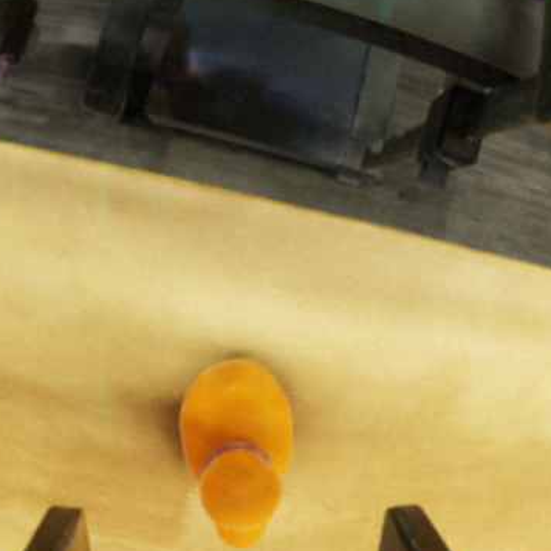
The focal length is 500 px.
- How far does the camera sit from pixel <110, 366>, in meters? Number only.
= 0.164
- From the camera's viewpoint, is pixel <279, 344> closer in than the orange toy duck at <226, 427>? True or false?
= false
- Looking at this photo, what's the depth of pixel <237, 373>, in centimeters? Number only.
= 14.2
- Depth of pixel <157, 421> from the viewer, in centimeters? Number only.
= 16.9
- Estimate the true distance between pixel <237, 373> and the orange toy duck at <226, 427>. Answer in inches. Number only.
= 0.7
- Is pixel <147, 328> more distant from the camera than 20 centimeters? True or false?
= false
